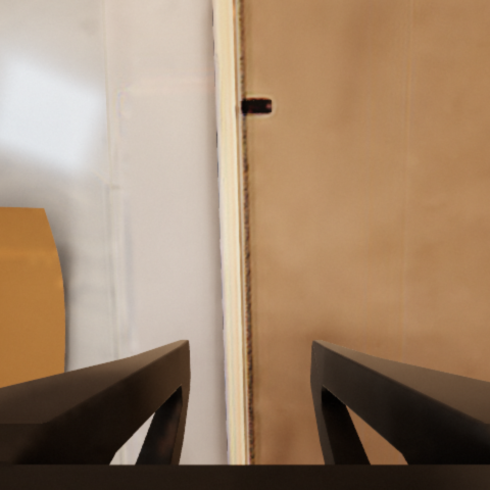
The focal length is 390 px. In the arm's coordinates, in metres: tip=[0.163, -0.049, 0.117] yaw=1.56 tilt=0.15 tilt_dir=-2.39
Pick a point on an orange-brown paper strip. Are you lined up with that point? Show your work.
Orange-brown paper strip: pixel (18, 328)
Spot straight below the gripper: (256, 326)
Offset right in the picture ~ -0.100 m
Offset up in the picture ~ -0.007 m
Picture right, in the arm's axes = (cos(yaw), sin(yaw)) = (cos(1.56), sin(1.56)) = (0.011, 1.000)
Picture up, in the arm's axes = (-sin(yaw), cos(yaw)) = (-1.000, 0.011)
Move = offset right * picture right + offset up * picture up = -0.100 * (0.011, 1.000) + (-0.007) * (-1.000, 0.011) = (0.006, -0.100) m
New position = tip + move = (0.163, -0.049) + (0.006, -0.100) = (0.169, -0.149) m
Distance to move = sqrt(0.006**2 + (-0.100)**2) = 0.100 m
Lined up (within 0.02 m)? 0.100 >= 0.02, so no
